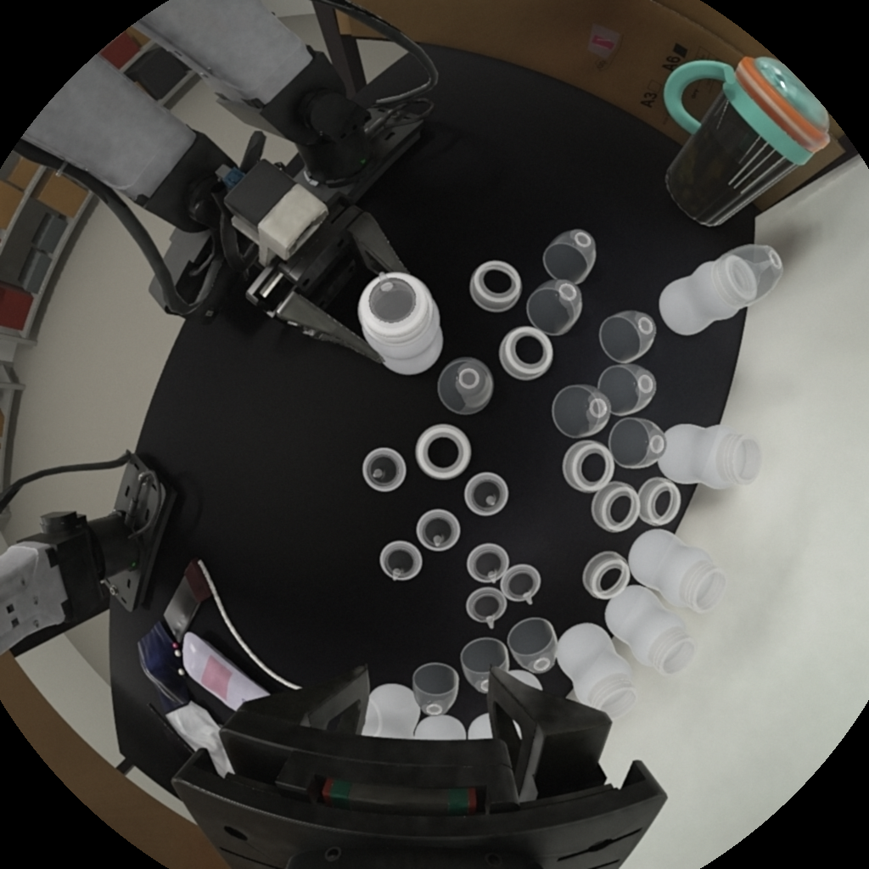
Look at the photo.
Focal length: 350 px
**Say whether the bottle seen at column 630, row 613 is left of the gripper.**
no

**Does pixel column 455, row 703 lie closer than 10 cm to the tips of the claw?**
no

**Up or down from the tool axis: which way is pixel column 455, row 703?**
down

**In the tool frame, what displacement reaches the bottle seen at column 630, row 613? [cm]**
17.0 to the right, 3.6 down, 11.6 forward

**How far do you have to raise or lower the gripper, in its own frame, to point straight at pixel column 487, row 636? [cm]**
6.5 down

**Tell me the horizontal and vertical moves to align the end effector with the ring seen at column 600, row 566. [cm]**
14.7 to the right, 0.5 up

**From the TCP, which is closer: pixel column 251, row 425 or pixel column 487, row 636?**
pixel column 487, row 636

